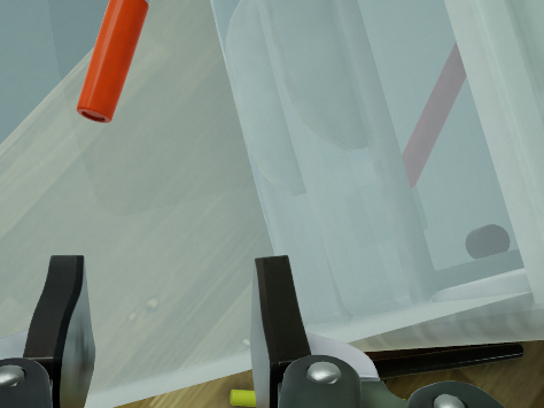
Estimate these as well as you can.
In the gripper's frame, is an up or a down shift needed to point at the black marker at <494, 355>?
Down
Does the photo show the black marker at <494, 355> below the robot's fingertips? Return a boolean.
True
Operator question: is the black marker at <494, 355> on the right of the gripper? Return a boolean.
True
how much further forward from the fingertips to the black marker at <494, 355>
28.4cm
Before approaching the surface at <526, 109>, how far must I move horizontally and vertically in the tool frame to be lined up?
9.7cm to the right, 1.8cm up
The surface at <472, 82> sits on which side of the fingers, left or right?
Right
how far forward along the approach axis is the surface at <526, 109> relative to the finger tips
6.9cm
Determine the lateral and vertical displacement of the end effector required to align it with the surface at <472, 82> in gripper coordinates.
8.8cm to the right, 2.1cm up
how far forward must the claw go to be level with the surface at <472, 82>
8.5cm
